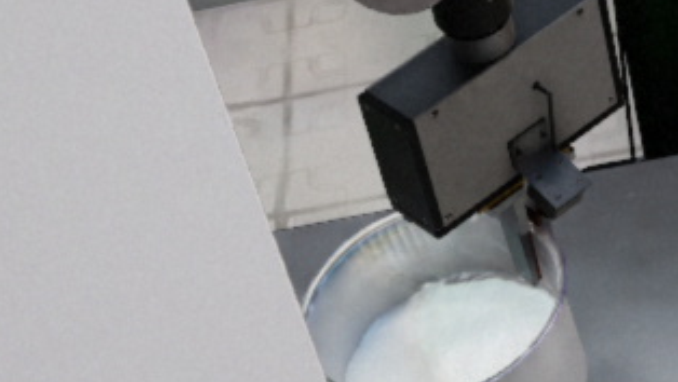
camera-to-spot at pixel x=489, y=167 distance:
41.9 inches
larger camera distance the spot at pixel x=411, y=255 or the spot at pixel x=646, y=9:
The spot at pixel x=646, y=9
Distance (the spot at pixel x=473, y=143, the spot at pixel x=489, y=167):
0.9 inches
